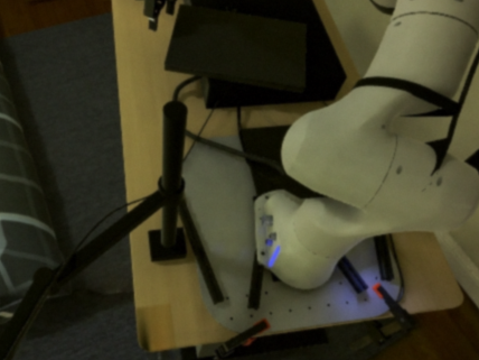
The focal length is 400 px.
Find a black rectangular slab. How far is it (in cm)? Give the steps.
Position in the image: (202, 39)
Opposite edges: (171, 36), (305, 58)
Apparent span = √((305 − 171)² + (58 − 36)²) = 136 px
True span ≈ 33.9 cm
Depth = focal length × true span ÷ apparent span = 400 × 33.9 ÷ 136 = 99.7 cm
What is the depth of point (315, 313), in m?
0.785
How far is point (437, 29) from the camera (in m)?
0.482
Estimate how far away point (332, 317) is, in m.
0.783
